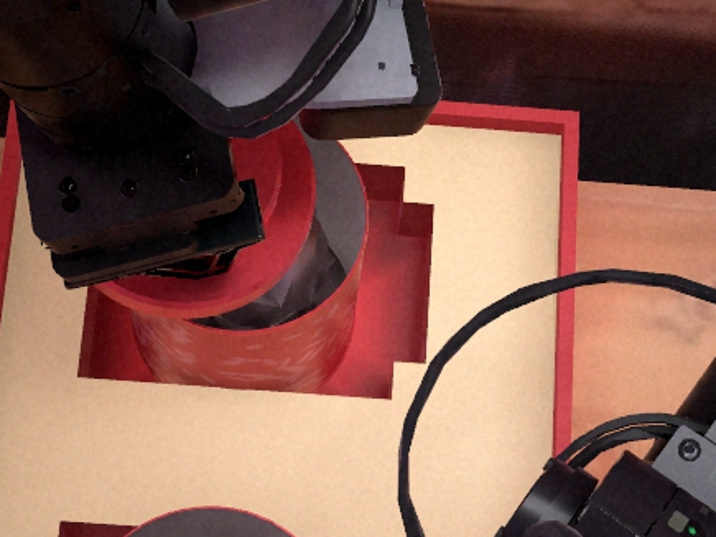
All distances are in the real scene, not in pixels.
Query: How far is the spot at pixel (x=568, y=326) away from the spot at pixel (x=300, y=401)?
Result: 113mm
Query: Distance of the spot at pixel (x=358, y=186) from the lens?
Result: 793mm
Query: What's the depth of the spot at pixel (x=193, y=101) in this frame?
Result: 583mm
